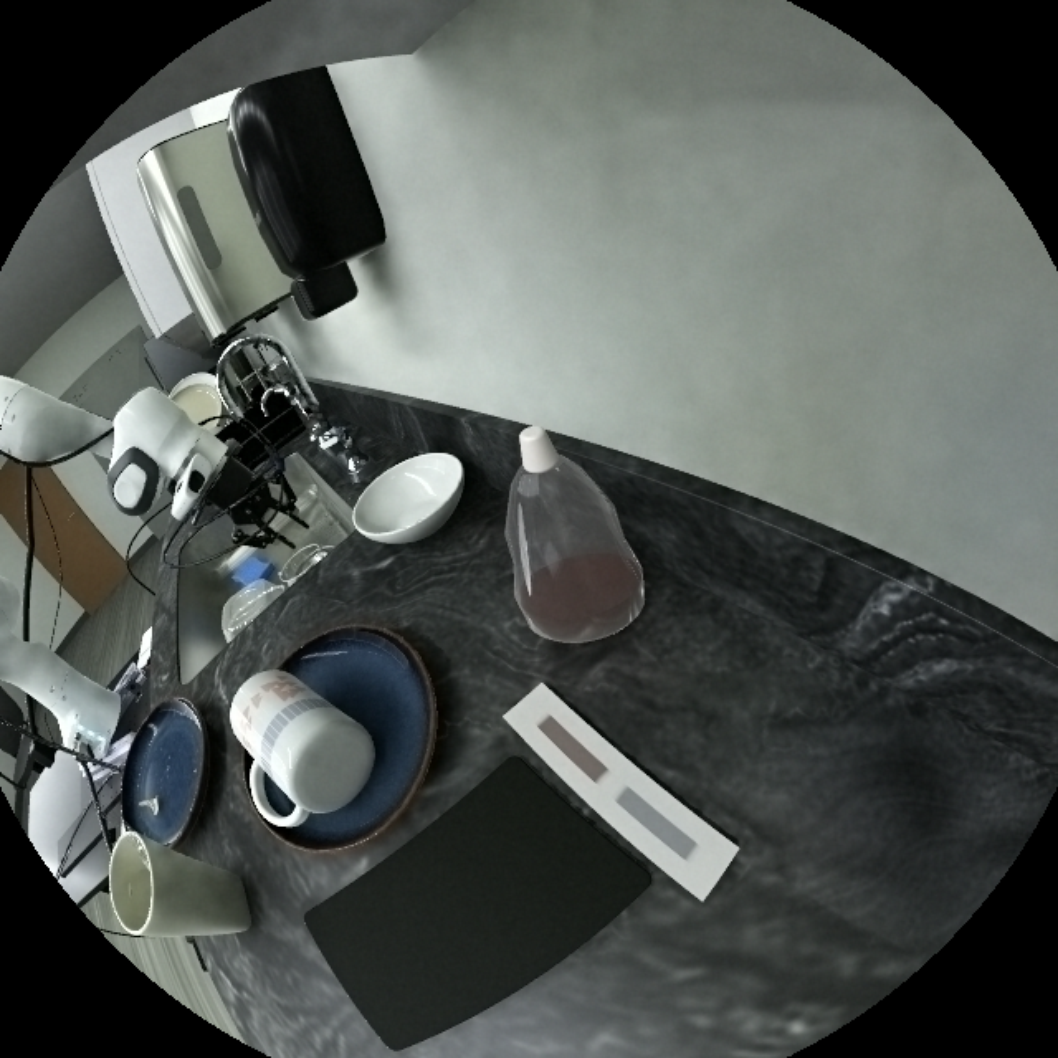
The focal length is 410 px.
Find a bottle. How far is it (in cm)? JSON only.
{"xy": [559, 514], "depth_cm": 23.5}
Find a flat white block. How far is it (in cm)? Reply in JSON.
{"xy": [698, 862], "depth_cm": 17.0}
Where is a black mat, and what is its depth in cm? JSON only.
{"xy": [419, 916], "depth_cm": 17.8}
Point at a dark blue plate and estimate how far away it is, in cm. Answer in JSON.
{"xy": [154, 769], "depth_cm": 29.0}
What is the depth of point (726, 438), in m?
0.231
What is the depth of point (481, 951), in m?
0.155
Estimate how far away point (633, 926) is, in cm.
15.4
